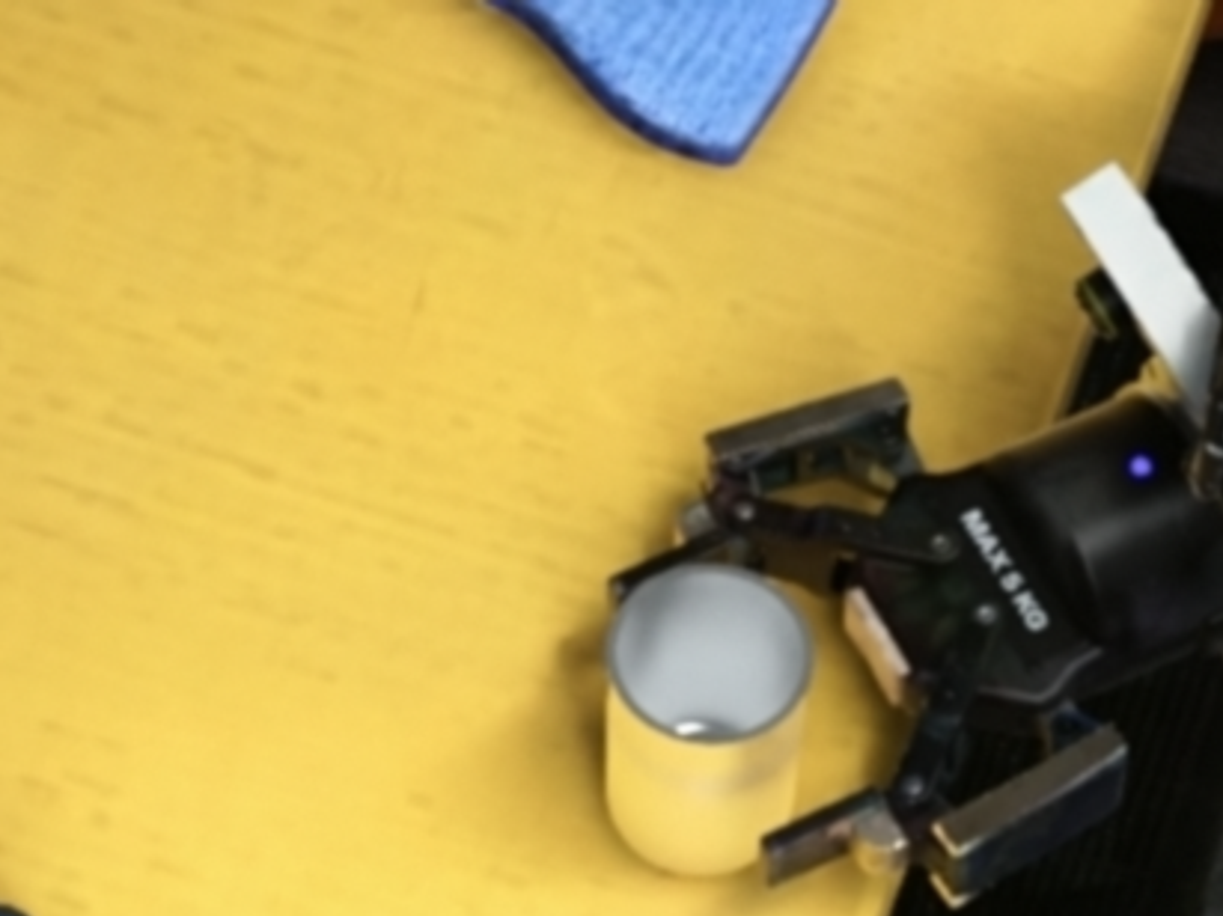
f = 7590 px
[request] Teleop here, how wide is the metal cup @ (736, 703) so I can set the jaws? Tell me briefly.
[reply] A grasp on the metal cup @ (736, 703) requires a jaw opening of about 0.05 meters.
